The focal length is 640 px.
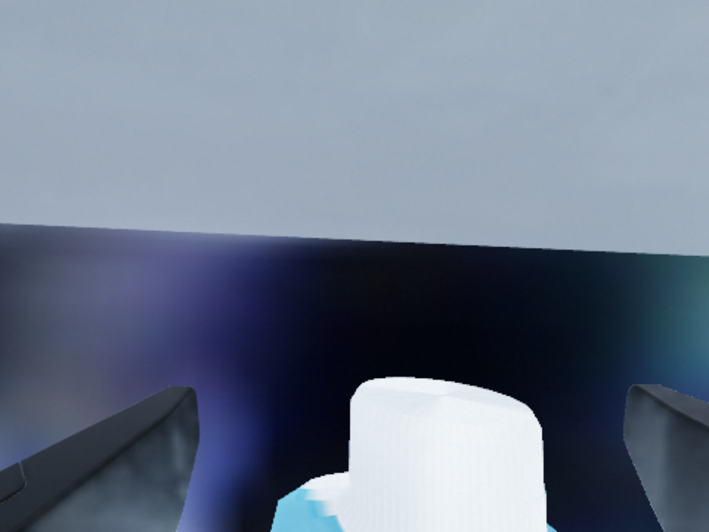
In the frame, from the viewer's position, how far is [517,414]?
10.4 cm

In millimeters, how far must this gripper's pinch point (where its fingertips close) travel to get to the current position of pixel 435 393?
6

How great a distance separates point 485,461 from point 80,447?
0.055m

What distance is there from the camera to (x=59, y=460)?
0.074 meters

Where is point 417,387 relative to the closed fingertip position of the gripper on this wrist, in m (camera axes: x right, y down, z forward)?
(0.002, -0.004, 0.005)

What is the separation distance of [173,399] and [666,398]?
74 millimetres

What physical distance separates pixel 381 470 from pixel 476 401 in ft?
0.071

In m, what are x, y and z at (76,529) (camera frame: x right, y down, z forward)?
(-0.030, 0.029, 0.068)

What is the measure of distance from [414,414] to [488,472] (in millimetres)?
13

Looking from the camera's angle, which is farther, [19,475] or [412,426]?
[412,426]

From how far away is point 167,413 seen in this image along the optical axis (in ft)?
0.301

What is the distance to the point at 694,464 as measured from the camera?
88 millimetres

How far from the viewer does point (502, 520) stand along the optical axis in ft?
0.306

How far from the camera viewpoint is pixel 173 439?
0.093 meters

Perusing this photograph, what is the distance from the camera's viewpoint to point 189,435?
4.03 inches

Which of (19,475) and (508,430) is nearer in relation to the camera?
(19,475)

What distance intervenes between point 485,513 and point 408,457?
13 mm

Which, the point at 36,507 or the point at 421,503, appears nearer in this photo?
the point at 36,507

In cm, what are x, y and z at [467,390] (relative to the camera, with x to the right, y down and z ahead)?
(2.0, 2.2, 11.6)

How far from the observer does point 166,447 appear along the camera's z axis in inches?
3.57

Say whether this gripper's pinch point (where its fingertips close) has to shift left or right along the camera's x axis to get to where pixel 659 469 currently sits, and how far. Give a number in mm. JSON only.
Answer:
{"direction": "right", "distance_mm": 35}

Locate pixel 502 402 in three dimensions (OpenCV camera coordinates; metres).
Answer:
(0.025, 0.023, 0.110)

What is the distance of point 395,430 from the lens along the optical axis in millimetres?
96

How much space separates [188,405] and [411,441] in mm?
36
